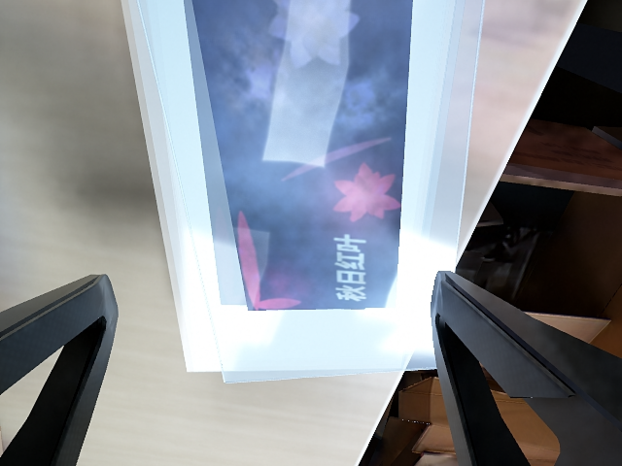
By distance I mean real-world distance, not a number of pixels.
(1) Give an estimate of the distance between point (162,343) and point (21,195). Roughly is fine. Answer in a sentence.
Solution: The Euclidean distance from point (162,343) to point (21,195) measures 3 inches.
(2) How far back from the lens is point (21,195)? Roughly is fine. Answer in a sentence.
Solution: Point (21,195) has a depth from the camera of 6 inches.
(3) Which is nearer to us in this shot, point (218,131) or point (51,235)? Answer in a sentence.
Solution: Of point (51,235) and point (218,131), the one nearer the lens is point (218,131).
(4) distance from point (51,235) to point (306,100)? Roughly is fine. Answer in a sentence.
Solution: The 3D distance between point (51,235) and point (306,100) comes to 4 inches.
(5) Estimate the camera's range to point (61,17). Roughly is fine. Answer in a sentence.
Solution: Relative to the camera, point (61,17) sits at a depth of 5 inches.
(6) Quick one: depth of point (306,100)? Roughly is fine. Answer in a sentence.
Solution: The z-distance from the camera to point (306,100) is 4 inches.
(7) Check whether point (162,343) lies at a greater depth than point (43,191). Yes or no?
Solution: yes
